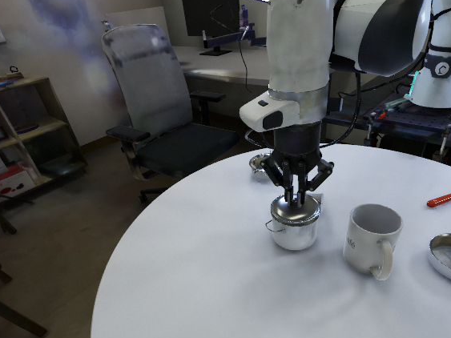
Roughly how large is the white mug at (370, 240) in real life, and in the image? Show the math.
True span ≈ 12.3 cm
Edges: (362, 272), (380, 205)
Span in pixels = √((380 − 362)² + (272 − 205)²) = 69 px
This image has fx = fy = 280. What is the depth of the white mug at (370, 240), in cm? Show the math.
Depth = focal length × true span ÷ span in pixels = 280 × 12.3 ÷ 69 = 49.9 cm
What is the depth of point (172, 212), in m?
0.700
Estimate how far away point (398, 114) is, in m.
0.923
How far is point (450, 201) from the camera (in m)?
0.635
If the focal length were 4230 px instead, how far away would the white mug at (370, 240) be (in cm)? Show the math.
Depth = focal length × true span ÷ span in pixels = 4230 × 12.3 ÷ 69 = 754.0 cm
